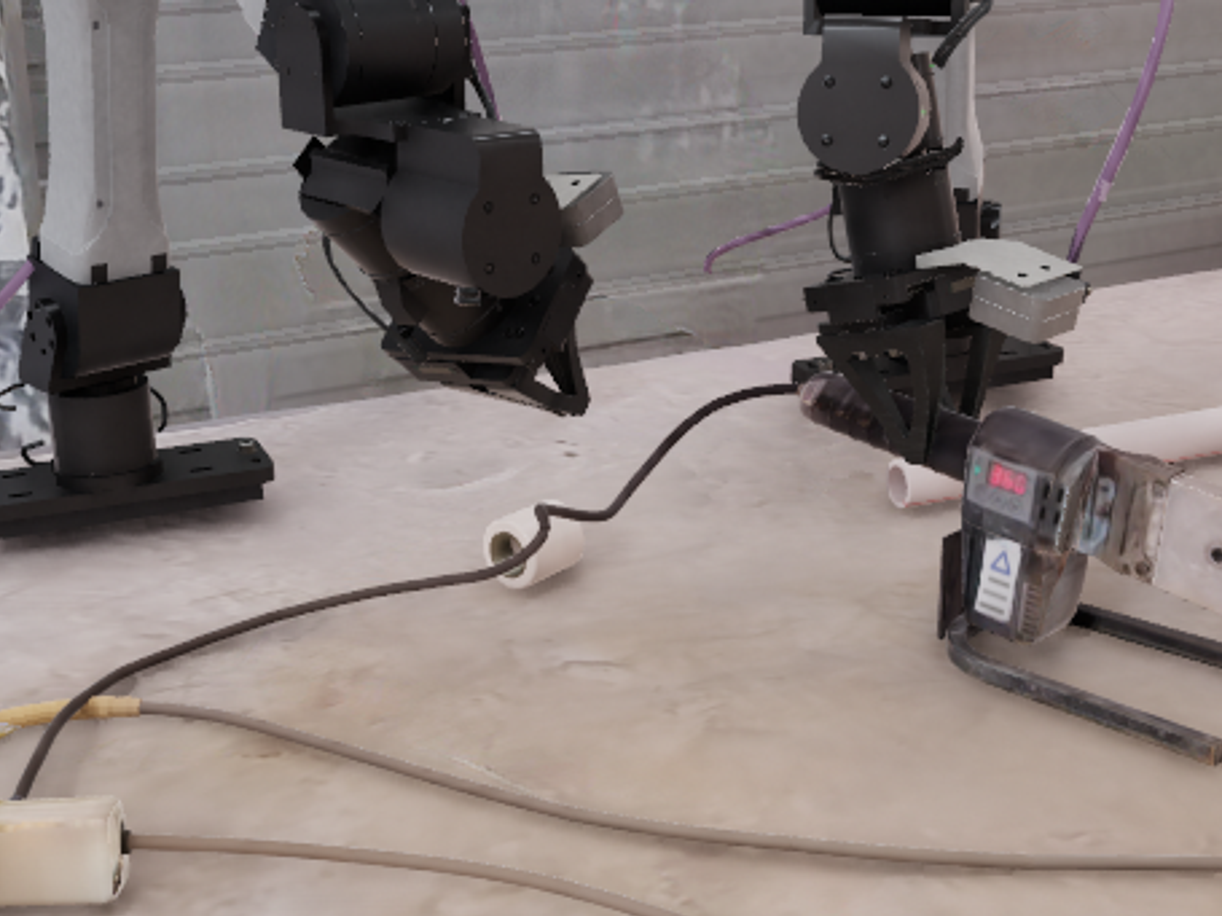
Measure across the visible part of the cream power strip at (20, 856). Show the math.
Real size ~ 4.2 cm
Edge pixels: (19, 800), (22, 904)
Size in the image = sqrt((22 - 19)**2 + (904 - 800)**2) = 104 px
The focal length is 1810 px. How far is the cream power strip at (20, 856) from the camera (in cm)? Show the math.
Depth = focal length * real size / size in the image = 1810 * 4.2 / 104 = 73.1 cm
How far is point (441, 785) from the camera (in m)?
0.82
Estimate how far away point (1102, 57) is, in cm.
199.5
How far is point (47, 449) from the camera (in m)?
1.30
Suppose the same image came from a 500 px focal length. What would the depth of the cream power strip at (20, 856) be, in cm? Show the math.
Depth = focal length * real size / size in the image = 500 * 4.2 / 104 = 20.2 cm
